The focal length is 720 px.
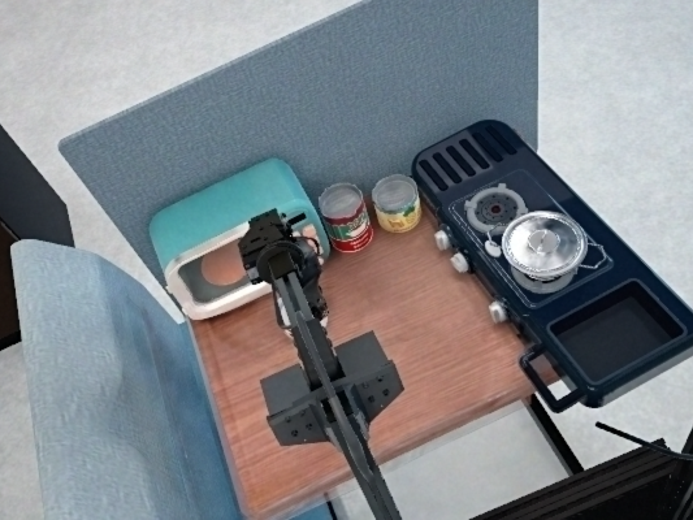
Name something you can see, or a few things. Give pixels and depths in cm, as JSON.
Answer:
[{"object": "silver lid", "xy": [542, 241], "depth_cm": 88.8}, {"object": "food can", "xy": [347, 206], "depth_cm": 102.5}, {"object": "yellow container", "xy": [398, 195], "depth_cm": 105.2}, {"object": "toy stove", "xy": [592, 311], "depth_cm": 91.1}]

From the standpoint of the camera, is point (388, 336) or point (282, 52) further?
point (388, 336)

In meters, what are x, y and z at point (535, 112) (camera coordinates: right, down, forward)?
(0.305, -0.239, 1.177)

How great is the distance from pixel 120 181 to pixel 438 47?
0.469 m

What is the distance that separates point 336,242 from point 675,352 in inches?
18.51

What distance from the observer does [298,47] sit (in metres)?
0.907

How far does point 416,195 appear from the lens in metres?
1.038

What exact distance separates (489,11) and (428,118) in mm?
178

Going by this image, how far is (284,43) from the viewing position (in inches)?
35.22

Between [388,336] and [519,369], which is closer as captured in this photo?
[519,369]

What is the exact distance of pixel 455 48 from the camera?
3.322 ft

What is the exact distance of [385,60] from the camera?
3.207 ft

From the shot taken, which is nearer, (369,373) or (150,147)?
(369,373)

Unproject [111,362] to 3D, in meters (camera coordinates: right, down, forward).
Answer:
(-0.318, 0.138, 0.966)

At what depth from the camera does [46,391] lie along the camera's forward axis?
35.57 inches

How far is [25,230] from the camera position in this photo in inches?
72.67

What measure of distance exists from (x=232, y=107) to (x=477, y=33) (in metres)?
0.359

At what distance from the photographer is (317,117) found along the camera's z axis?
1.002 meters
